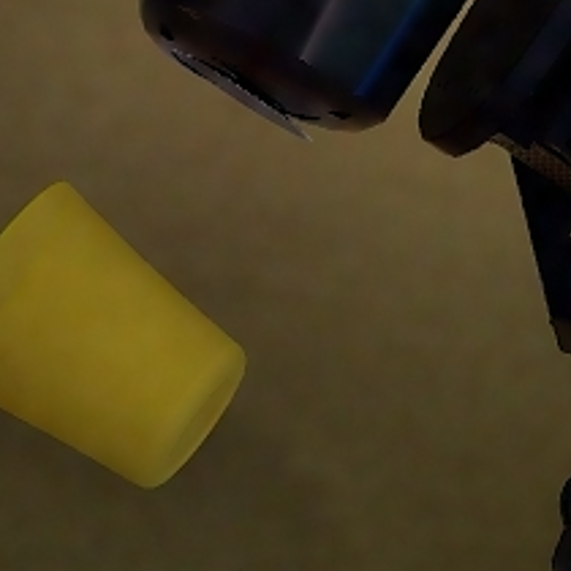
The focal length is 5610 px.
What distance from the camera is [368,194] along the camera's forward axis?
1893mm

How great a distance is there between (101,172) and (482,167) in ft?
0.422

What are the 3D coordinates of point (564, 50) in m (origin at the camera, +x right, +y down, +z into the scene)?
(0.076, -0.064, 1.538)

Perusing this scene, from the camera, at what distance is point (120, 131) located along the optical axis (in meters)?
1.905

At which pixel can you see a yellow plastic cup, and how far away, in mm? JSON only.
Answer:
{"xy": [80, 349], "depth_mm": 1794}

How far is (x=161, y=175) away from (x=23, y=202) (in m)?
0.048

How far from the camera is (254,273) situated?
6.161 feet

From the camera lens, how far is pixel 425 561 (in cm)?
182.6

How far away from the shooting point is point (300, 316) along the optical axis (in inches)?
73.62

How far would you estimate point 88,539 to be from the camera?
182.9cm

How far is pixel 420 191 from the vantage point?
1894 millimetres

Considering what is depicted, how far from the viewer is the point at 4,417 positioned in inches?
72.87

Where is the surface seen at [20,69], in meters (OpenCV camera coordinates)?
(-0.091, -0.074, 1.917)
